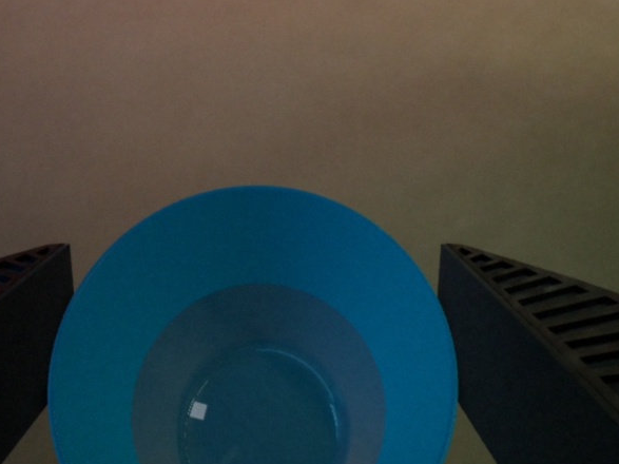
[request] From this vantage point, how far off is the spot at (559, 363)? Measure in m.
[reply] 0.070
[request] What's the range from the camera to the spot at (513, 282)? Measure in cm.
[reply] 9.6
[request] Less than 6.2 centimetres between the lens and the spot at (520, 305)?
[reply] No.
